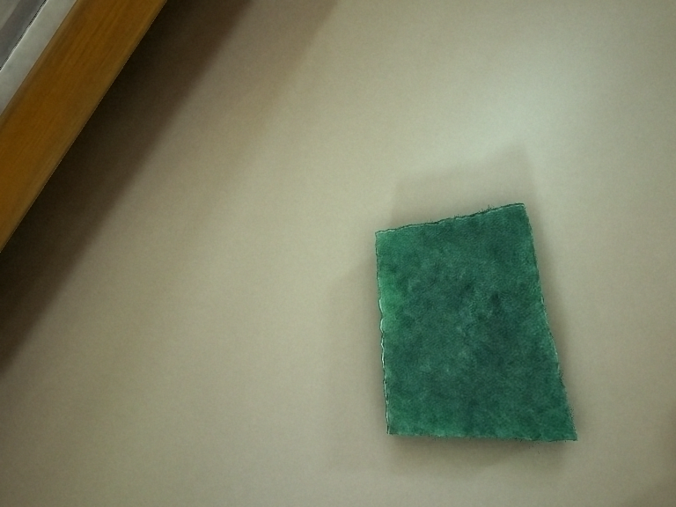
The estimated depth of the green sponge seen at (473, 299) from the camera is 123 millimeters.
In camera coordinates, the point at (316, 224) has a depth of 186 millimeters.
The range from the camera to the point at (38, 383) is 246 millimeters.
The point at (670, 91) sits 135 millimeters from the camera.
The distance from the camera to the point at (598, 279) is 127 millimeters.
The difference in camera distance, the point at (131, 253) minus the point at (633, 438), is 133 millimeters.
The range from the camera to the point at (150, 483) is 183 millimeters.
